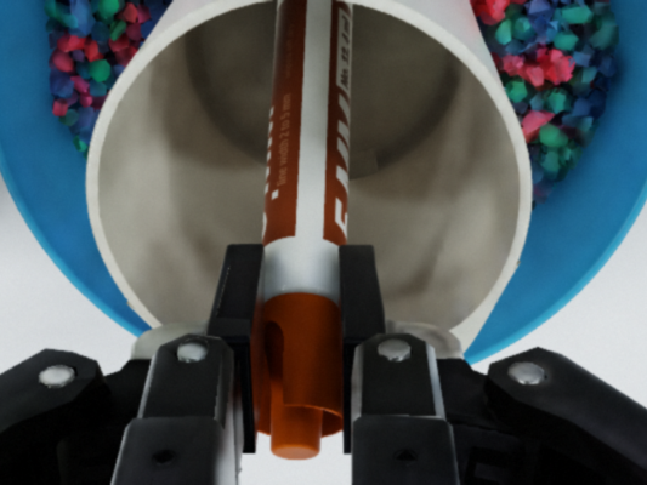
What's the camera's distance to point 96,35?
About 24.7 centimeters.
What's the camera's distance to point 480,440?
About 12.8 centimeters.
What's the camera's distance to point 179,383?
About 12.6 centimeters.
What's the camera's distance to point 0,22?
About 23.1 centimeters.
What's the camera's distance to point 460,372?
About 13.9 centimeters.
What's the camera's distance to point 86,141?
About 26.1 centimeters.
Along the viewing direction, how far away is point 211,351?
About 13.4 centimeters.
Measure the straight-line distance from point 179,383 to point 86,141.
About 15.0 centimeters.
